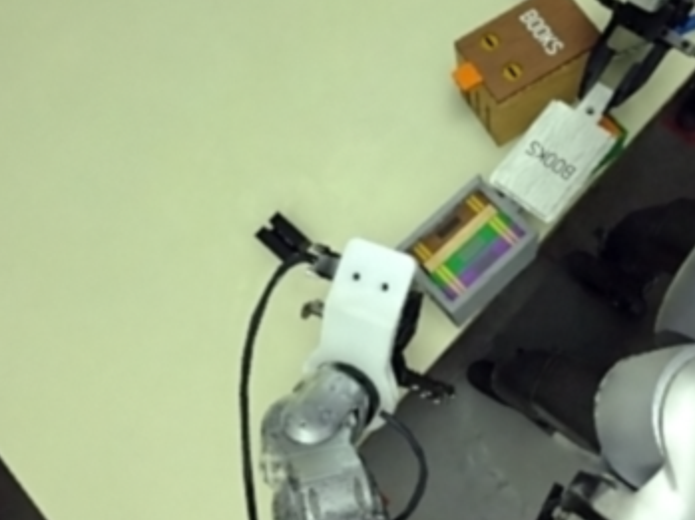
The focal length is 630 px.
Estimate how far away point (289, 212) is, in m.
0.64
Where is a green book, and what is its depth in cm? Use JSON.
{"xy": [445, 275], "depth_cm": 53.5}
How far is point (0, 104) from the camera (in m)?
0.72
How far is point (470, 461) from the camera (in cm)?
127.8
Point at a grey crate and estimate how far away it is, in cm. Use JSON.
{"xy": [512, 260], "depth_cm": 53.1}
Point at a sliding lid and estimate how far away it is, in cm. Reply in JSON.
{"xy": [532, 164], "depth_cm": 54.4}
